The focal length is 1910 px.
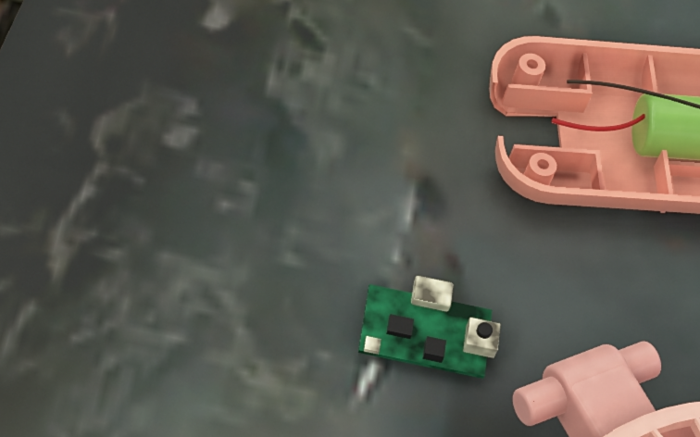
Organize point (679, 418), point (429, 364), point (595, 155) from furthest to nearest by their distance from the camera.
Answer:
point (595, 155) → point (429, 364) → point (679, 418)

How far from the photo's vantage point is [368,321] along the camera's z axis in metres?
0.388

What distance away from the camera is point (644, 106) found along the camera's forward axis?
0.418m

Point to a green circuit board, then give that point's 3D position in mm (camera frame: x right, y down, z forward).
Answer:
(418, 318), at (14, 21, 391)

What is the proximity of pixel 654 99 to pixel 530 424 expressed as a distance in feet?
0.320

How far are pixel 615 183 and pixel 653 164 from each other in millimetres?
11

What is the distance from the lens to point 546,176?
16.03 inches

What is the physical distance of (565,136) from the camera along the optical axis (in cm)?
42.5

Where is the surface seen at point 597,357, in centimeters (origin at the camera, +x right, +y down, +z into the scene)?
(4.6, 2.6, 35.4)

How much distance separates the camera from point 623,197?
0.407 metres

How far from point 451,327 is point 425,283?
10mm

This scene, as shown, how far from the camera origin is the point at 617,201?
0.408 meters

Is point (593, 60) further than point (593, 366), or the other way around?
point (593, 60)

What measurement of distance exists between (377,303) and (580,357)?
5.3cm

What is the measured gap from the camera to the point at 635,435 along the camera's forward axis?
33.8cm

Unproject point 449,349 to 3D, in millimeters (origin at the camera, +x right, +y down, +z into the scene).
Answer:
(20, 27, 388)

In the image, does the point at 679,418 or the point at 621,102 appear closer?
the point at 679,418

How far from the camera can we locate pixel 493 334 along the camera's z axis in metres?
0.387
